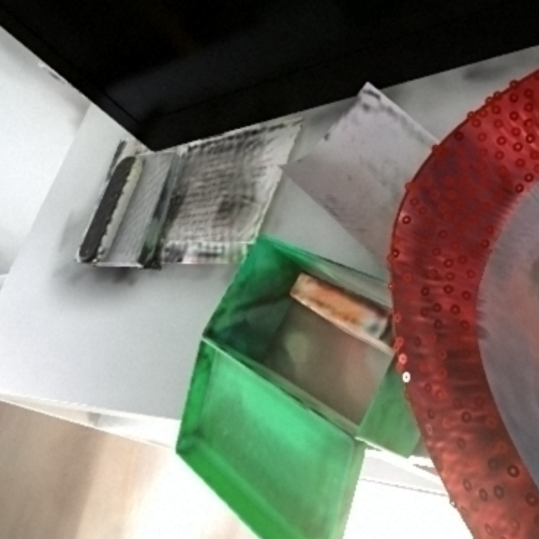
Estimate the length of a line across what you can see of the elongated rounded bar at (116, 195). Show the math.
Physical size ≈ 13.2 cm
Endpoints: (87, 264), (133, 156)
Apparent size = √((133 - 87)² + (264 - 156)²) = 117 px
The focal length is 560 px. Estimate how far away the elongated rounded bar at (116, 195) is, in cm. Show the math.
Depth = focal length × physical size / apparent size = 560 × 13.2 / 117 = 63.2 cm
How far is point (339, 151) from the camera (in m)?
0.453
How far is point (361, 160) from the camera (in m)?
0.436
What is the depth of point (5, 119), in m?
1.029
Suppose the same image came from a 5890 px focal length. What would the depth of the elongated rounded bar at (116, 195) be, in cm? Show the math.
Depth = focal length × physical size / apparent size = 5890 × 13.2 / 117 = 664.5 cm
